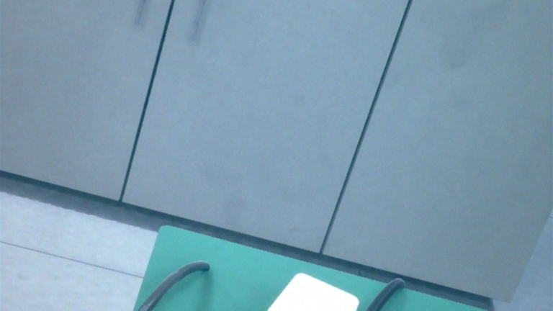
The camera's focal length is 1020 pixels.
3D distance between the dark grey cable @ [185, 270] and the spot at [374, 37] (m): 1.51
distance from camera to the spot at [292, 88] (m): 1.85
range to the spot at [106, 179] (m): 1.92
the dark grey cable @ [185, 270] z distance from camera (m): 0.34
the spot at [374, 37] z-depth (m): 1.81
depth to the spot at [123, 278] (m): 1.78
